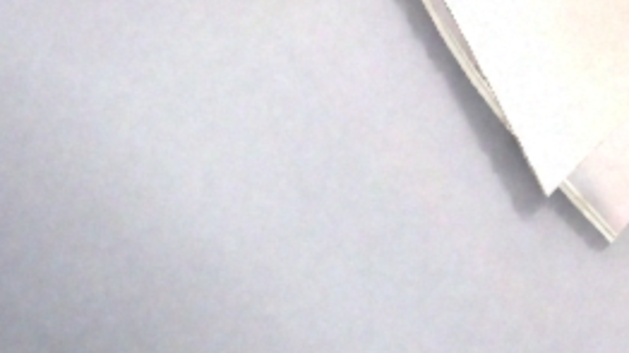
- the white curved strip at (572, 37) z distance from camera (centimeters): 16
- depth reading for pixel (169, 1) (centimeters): 16
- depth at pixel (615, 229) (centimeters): 15
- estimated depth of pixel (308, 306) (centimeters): 15
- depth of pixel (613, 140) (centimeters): 15
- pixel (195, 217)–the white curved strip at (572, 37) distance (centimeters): 6
